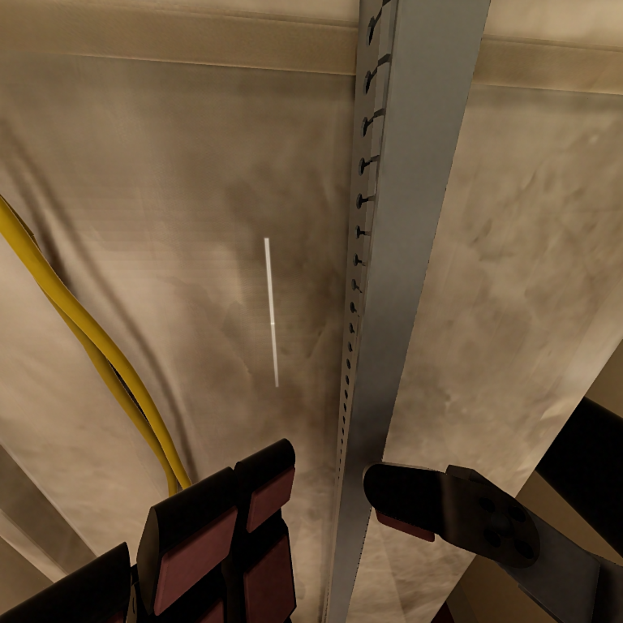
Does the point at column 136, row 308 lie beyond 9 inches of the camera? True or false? False
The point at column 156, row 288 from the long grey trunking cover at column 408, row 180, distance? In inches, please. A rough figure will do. 5 inches
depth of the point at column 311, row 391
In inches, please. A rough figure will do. 6 inches
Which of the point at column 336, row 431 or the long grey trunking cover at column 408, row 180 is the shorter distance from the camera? The long grey trunking cover at column 408, row 180
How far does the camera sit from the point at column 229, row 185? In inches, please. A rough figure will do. 4 inches
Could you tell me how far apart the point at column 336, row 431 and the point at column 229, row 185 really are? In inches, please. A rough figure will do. 7 inches
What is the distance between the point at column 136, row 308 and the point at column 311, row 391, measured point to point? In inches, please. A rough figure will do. 5 inches
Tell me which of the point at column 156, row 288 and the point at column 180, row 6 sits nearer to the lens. The point at column 180, row 6
